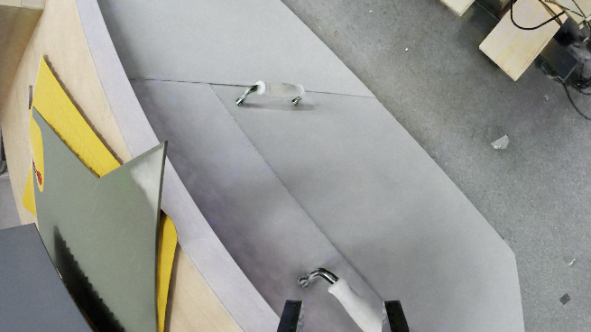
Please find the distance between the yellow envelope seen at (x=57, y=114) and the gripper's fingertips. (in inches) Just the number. 12.4
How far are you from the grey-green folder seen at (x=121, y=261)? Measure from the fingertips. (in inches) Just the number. 6.6
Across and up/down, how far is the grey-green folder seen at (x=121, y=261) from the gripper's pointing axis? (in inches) left 6.3; down 0.6
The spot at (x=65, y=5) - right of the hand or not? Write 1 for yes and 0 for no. 0
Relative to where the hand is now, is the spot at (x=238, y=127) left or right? left
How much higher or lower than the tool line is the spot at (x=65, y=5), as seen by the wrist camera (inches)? up 8.3
